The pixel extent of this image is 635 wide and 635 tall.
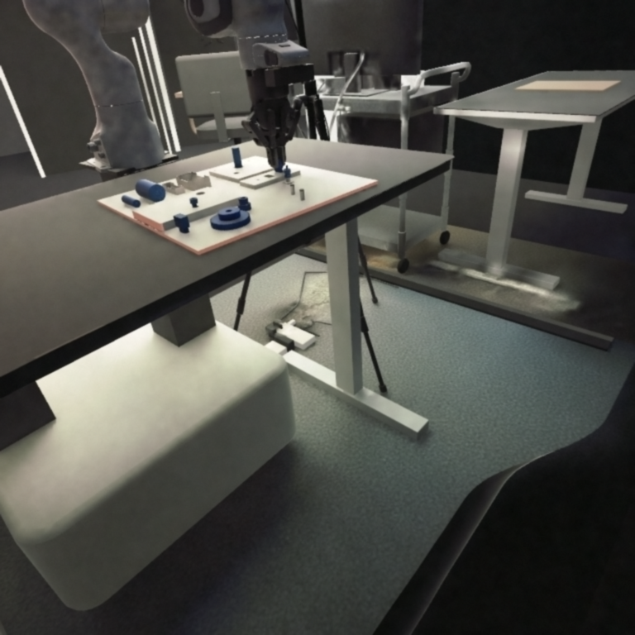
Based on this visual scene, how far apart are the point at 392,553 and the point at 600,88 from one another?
2.189 metres

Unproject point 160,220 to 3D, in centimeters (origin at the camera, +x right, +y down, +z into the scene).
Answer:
(-24.5, -15.2, 69.9)

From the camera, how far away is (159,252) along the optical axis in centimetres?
64.4

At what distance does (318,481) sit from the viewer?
4.236 feet

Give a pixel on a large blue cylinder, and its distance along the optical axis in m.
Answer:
(150,190), 0.807 m

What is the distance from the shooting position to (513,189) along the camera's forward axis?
6.512 feet

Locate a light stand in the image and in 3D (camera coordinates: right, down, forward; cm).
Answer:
(316,112), at (-0.4, -59.9, 130.3)

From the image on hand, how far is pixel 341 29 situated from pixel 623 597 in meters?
2.291

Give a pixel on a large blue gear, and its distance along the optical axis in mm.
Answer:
(234, 217), 684 mm

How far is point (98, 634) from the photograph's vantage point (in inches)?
39.38

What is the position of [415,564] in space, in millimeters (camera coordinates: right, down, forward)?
(235, 593, 1074)

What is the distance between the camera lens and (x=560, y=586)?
1.008m

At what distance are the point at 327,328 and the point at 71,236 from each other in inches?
51.34

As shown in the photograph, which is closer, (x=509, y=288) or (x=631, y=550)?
(x=631, y=550)

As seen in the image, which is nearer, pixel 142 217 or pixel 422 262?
pixel 142 217

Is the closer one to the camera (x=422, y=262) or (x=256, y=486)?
(x=256, y=486)

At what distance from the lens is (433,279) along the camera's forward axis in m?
2.233

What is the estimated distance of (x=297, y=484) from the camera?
1290 mm

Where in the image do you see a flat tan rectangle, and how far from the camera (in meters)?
[546, 86], 2.217 meters

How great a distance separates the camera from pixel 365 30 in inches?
78.59

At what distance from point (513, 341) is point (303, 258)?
1243mm

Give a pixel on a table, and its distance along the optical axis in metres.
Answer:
(572, 112), 1.676 metres
